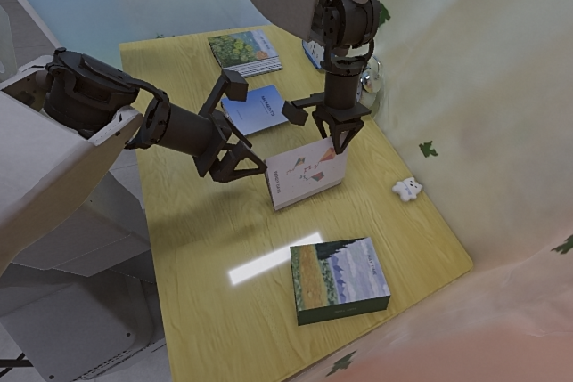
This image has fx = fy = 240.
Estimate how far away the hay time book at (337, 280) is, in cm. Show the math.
Actual size ≈ 17.5 cm
Edges: (293, 286), (383, 275)
Apparent size = sqrt((383 - 293)^2 + (286 - 275)^2) = 91 px
Distance = focal length * actual size / apparent size = 240 * 17.5 / 91 = 46.2 cm
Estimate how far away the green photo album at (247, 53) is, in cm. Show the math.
Actual size ≈ 18.1 cm
Edges: (216, 59), (275, 49)
Apparent size = sqrt((275 - 216)^2 + (59 - 49)^2) = 60 px
Distance = focal length * actual size / apparent size = 240 * 18.1 / 60 = 72.4 cm
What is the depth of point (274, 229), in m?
0.513
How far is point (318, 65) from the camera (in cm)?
77.7
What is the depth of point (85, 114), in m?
0.241
